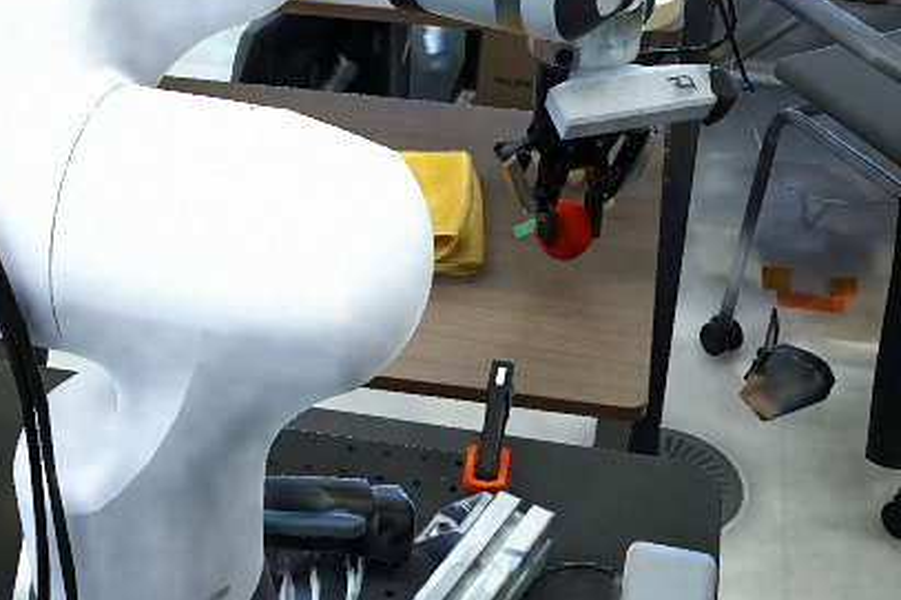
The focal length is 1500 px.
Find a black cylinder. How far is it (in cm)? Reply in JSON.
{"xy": [353, 512], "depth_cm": 92.9}
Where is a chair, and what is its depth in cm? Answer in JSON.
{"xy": [862, 87], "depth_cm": 204.4}
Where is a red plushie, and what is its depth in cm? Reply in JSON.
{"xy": [572, 238], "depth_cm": 127.8}
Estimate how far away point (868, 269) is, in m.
2.538
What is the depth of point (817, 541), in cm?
204.3
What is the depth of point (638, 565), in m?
0.833
